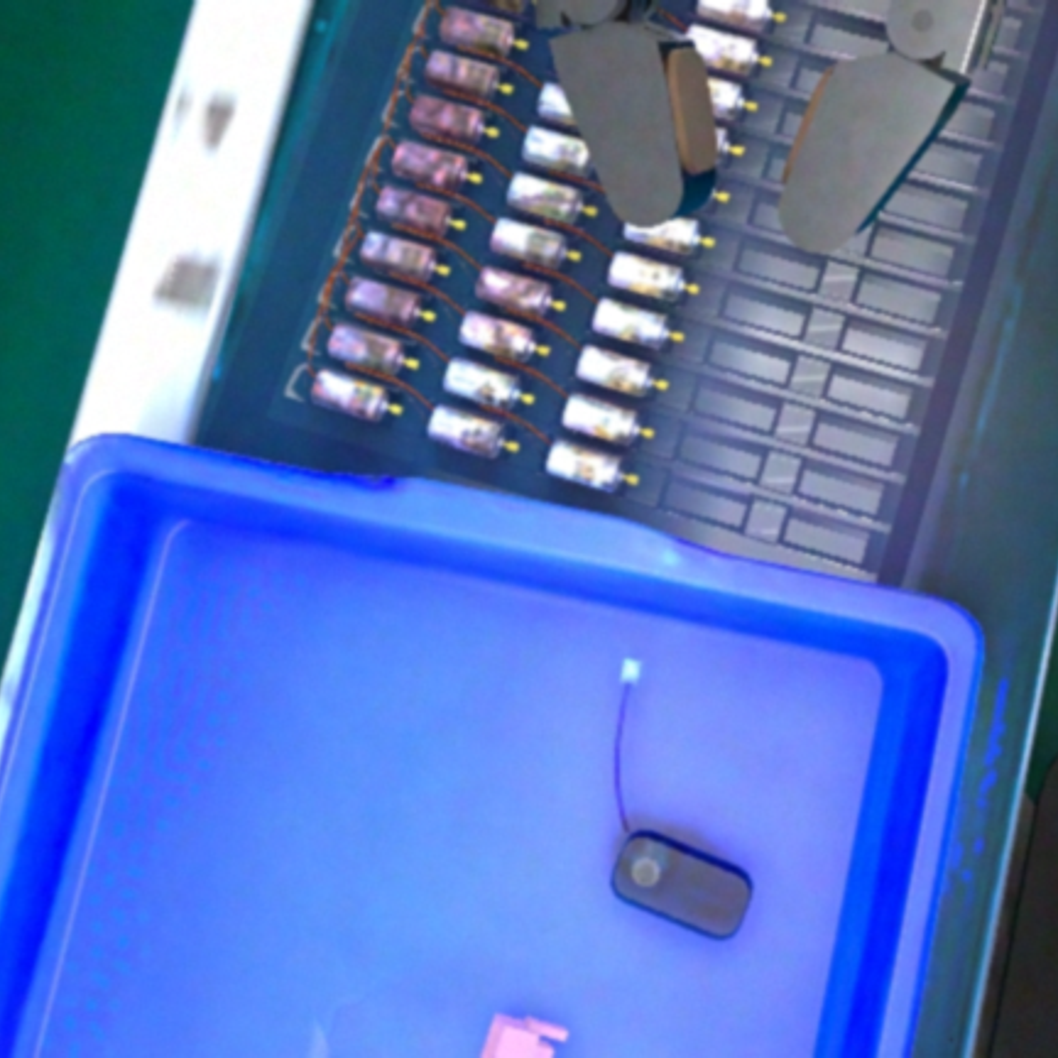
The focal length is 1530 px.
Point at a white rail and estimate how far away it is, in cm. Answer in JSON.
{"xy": [128, 375], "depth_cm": 53.9}
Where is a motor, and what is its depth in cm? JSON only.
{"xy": [630, 324], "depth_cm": 50.0}
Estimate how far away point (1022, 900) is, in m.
0.987
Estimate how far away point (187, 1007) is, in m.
0.502
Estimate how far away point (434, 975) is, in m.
0.500
